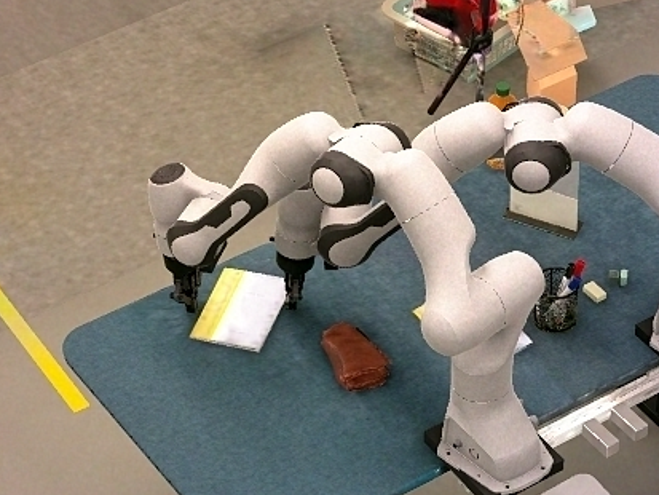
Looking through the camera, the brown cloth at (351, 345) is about 4.39 m away.
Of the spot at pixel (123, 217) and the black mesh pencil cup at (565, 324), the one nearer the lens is the black mesh pencil cup at (565, 324).
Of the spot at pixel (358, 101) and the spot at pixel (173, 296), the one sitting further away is the spot at pixel (358, 101).
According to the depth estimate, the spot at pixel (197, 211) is 4.23 m from the camera.
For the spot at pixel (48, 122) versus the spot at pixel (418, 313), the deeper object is the spot at pixel (48, 122).
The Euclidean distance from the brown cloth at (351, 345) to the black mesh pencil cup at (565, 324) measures 0.42 m.
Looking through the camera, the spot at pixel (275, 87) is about 6.24 m away.
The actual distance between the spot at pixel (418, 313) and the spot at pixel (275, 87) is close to 1.88 m.
